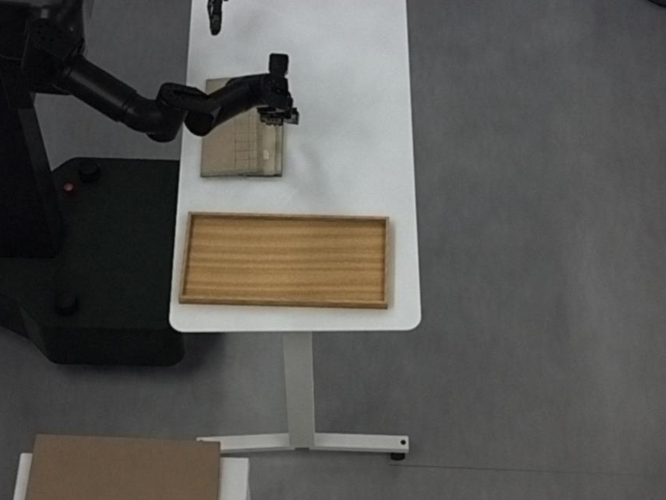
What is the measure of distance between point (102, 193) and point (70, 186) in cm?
9.6

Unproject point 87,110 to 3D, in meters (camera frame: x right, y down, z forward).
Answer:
(-0.821, -0.468, 4.929)

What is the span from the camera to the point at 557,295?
4.50 m

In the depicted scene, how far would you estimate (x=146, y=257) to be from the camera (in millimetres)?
4160

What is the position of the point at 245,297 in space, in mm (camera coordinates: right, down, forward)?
(-208, 113, 3499)

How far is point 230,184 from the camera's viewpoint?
3734 millimetres

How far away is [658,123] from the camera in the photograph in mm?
4917

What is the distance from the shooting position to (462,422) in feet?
13.87

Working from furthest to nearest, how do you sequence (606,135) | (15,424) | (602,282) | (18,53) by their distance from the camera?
(606,135) → (602,282) → (15,424) → (18,53)

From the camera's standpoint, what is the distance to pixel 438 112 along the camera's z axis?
4.94 metres

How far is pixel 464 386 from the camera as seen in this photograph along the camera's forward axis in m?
4.30

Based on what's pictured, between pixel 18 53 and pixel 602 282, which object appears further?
pixel 602 282

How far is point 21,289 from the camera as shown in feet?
13.44

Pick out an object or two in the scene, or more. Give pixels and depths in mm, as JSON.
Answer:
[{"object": "wooden tray", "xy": [378, 303], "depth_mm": 3488}]

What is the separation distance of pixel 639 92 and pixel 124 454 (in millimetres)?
2323

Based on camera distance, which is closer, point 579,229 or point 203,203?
point 203,203

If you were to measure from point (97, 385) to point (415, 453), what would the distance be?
948 mm

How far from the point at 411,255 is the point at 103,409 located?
1.16 meters
